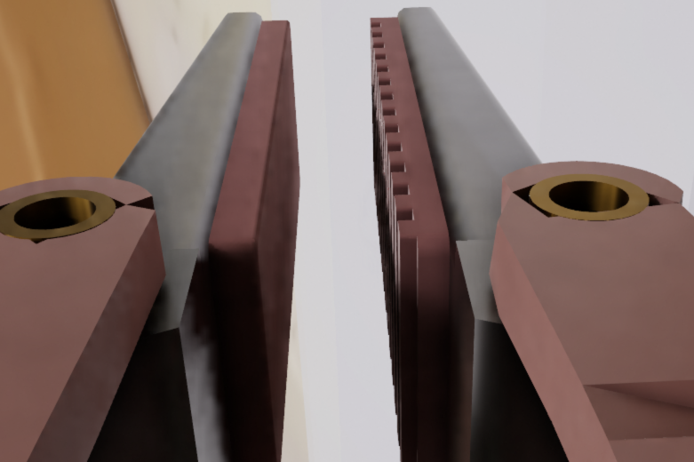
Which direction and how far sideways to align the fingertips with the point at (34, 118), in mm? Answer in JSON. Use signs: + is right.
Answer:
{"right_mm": -125}
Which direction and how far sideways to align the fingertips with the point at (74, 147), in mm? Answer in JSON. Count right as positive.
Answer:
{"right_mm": -109}
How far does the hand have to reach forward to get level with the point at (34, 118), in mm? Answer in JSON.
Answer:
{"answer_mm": 295}
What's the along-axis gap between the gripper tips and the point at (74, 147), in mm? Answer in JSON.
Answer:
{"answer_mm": 287}
